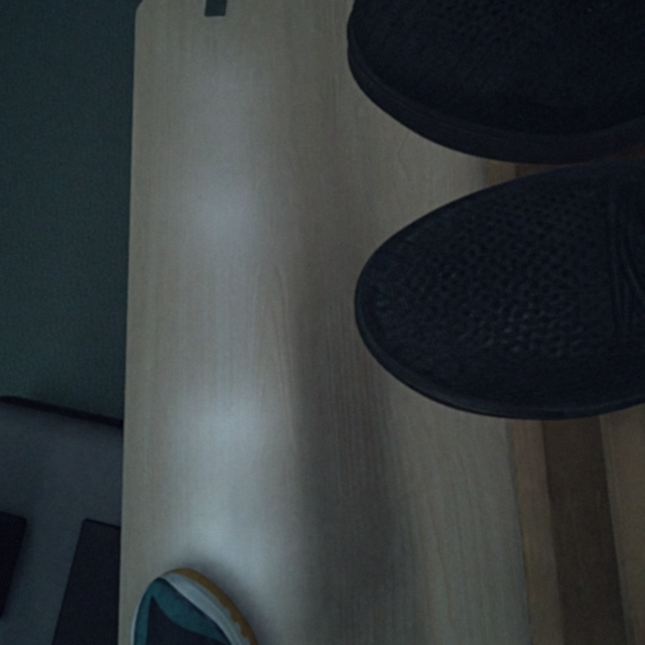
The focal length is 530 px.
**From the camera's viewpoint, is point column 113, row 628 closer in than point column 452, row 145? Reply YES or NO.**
NO

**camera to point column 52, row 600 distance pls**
I'd estimate 81.4 cm.

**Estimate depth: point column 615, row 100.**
Somewhere near 20.8 cm.

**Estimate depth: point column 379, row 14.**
I'd say 21.2 cm.

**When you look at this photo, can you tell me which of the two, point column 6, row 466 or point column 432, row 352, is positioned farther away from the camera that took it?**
Point column 6, row 466, it's more distant.

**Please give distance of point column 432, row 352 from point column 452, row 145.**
Straight line: 10.8 cm.

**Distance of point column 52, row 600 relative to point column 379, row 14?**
It comes to 92.6 cm.

